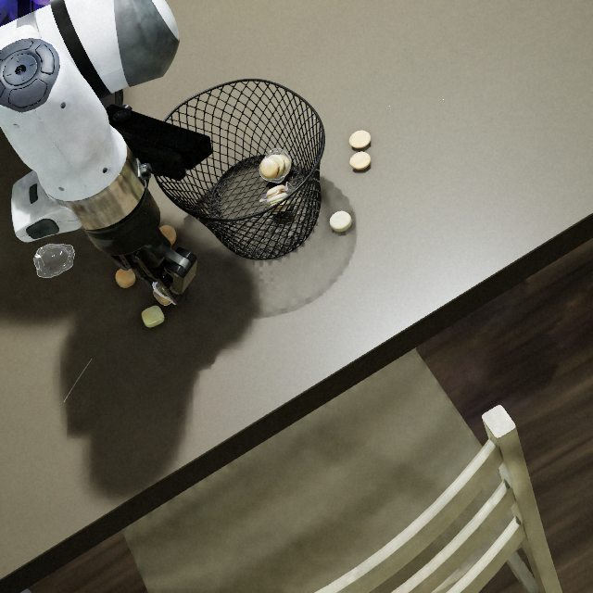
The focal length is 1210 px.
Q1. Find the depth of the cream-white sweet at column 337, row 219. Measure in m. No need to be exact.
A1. 1.3

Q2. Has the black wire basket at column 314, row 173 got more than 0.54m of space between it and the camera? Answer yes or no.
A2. yes

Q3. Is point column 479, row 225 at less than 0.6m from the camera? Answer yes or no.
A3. no

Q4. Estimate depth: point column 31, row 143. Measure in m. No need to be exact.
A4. 1.0

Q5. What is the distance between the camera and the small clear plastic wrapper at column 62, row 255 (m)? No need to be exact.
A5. 1.4

